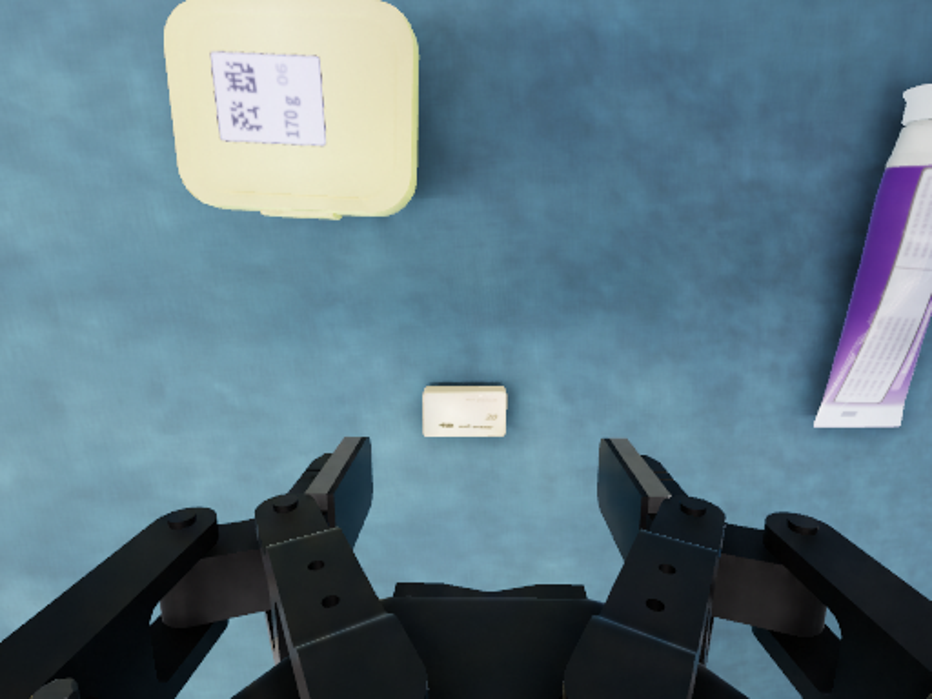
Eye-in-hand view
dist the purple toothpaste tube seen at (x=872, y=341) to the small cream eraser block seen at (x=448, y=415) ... 21 centimetres
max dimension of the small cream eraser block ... 4 centimetres
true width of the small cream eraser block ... 3 centimetres
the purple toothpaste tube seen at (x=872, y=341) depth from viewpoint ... 24 centimetres
